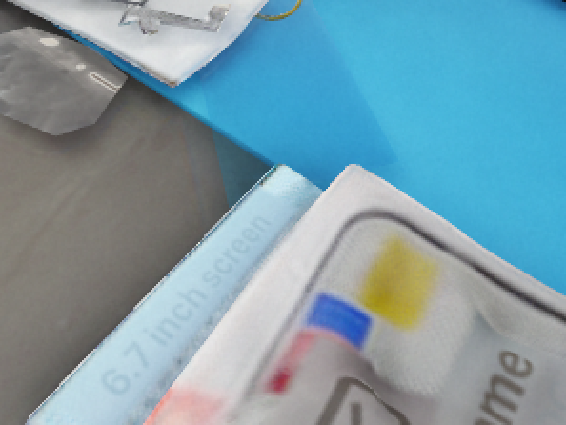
(1) closest to cam between the translucent grey film at (71, 100) and point (443, 283)?
Solution: That's point (443, 283).
(2) The small grey metallic strip at (145, 23) vs point (181, 385), which is nearer the lens?
Solution: Point (181, 385), it seems.
(3) I'm wondering how far the translucent grey film at (71, 100) is from point (496, 416). (Unit: cm)
Solution: About 11.9 centimetres apart.
